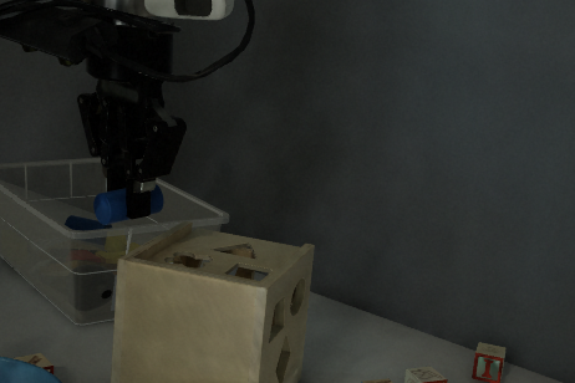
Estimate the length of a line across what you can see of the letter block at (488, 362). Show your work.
Actual size ≈ 3.1 cm
Endpoints: (474, 360), (503, 366)
Size in pixels = √((503 − 474)² + (366 − 360)²) = 30 px
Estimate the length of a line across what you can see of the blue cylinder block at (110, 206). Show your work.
Actual size ≈ 2.8 cm
Endpoints: (108, 191), (114, 222)
Size in pixels = √((114 − 108)² + (222 − 191)²) = 32 px
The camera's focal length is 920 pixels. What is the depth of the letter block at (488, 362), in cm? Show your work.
Distance = focal length × actual size ÷ size in pixels = 920 × 3.1 ÷ 30 = 95.1 cm
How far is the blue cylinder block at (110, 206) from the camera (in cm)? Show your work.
Distance = focal length × actual size ÷ size in pixels = 920 × 2.8 ÷ 32 = 80.5 cm
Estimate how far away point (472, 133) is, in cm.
101.8
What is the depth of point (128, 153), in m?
0.801
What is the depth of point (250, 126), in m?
1.214
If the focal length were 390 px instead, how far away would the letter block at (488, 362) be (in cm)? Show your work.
Distance = focal length × actual size ÷ size in pixels = 390 × 3.1 ÷ 30 = 40.3 cm
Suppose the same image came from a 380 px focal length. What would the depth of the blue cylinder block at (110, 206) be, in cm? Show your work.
Distance = focal length × actual size ÷ size in pixels = 380 × 2.8 ÷ 32 = 33.2 cm
